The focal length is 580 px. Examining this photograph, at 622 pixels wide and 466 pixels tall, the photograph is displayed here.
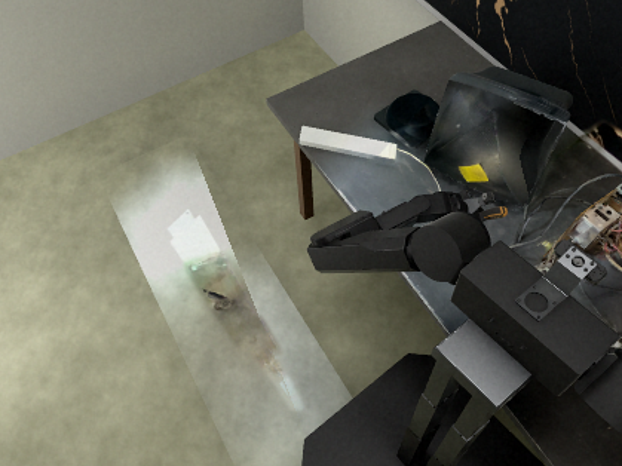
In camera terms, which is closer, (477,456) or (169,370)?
(477,456)

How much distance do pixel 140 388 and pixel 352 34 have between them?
2016 mm

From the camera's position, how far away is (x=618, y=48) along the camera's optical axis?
5.525 ft

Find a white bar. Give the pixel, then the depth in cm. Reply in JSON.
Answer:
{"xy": [352, 141], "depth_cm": 195.9}

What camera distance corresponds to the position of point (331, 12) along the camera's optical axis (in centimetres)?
310.4

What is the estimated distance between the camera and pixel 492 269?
109.9 centimetres

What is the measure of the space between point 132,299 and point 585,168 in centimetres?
185.3

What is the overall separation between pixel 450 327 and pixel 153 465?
50.41 inches

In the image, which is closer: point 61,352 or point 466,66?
point 466,66

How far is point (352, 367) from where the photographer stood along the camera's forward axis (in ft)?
7.668

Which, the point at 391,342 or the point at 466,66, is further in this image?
the point at 391,342

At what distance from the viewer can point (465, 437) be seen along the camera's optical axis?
4.306 ft

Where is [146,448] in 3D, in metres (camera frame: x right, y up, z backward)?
(-0.638, -0.836, -2.176)

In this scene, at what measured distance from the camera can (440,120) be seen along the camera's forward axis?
1.831 m

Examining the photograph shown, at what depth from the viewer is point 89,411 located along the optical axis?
7.419 feet

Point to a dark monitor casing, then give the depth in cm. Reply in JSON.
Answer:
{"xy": [511, 155], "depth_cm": 190.2}

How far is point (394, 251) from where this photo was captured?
1250mm

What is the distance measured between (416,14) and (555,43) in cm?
73.2

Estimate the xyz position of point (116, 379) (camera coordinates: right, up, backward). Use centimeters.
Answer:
(-81.0, -60.9, -233.5)
